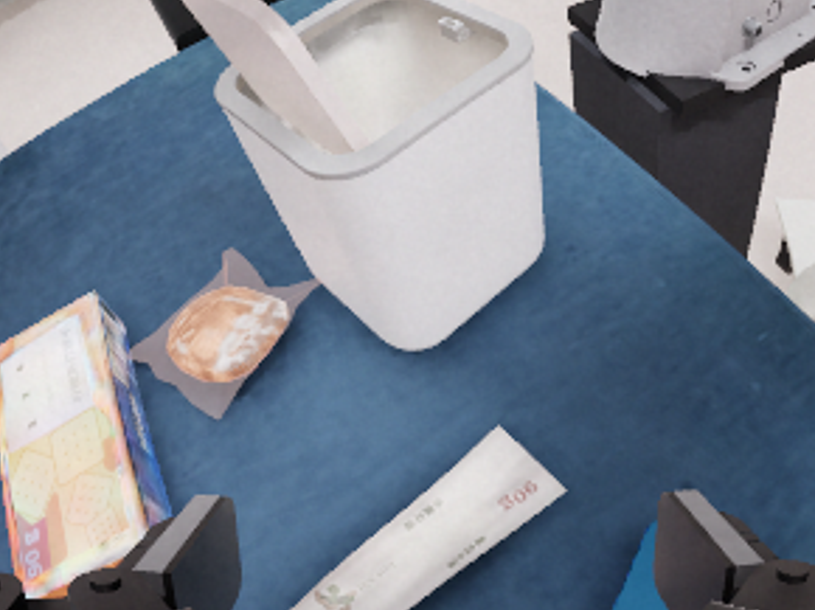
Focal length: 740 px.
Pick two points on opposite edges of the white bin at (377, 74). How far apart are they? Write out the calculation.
Physical span ≈ 16.3 cm
Edges: (261, 176), (530, 30)
Span in the image = √((530 - 261)² + (176 - 30)²) = 306 px
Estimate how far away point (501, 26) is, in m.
0.367
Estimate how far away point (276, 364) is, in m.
0.468
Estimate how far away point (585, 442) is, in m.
0.404
